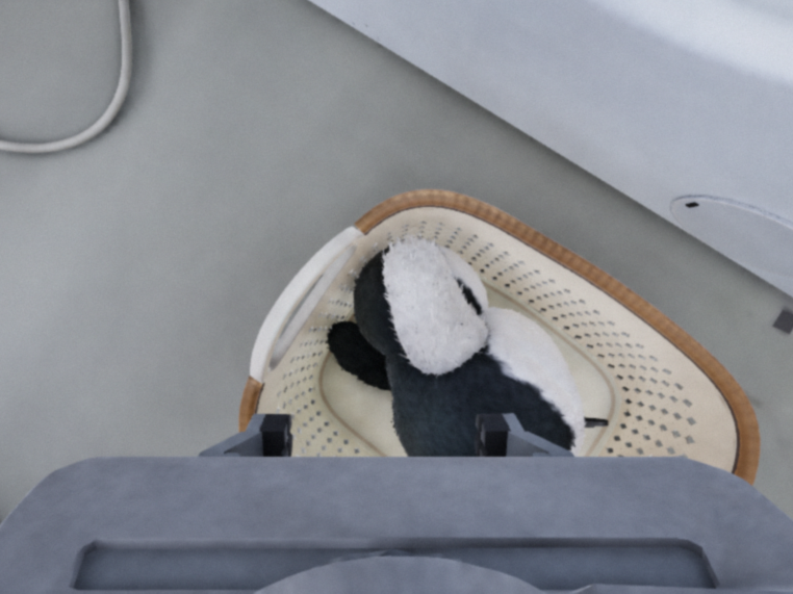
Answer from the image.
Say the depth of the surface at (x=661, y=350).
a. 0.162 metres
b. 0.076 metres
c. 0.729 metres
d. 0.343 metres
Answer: d.
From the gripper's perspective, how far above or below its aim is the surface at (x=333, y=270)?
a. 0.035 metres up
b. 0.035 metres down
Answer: a.
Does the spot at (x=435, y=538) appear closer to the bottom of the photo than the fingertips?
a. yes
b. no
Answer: a.
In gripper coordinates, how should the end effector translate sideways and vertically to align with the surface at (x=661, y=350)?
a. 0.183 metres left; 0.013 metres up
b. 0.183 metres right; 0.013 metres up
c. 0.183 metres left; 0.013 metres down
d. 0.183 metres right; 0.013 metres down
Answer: d.
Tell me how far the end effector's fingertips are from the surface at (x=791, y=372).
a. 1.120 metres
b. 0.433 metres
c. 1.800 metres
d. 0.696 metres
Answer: b.
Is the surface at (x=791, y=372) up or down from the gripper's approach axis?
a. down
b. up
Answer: a.
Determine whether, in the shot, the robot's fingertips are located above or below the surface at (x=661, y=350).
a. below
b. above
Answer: a.
